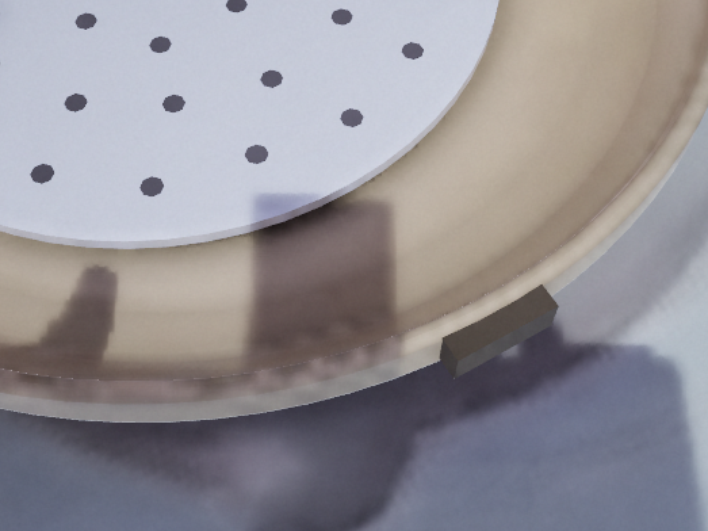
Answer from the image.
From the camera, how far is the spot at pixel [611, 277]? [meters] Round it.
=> 0.27 m
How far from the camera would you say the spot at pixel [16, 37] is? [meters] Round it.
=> 0.24 m
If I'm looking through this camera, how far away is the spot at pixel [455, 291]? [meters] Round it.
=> 0.21 m
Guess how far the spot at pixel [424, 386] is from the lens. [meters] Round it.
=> 0.25 m
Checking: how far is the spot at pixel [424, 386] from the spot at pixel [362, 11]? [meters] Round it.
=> 0.09 m
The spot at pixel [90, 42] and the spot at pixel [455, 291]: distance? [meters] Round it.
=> 0.10 m
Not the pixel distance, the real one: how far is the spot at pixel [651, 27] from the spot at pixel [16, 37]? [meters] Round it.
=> 0.15 m
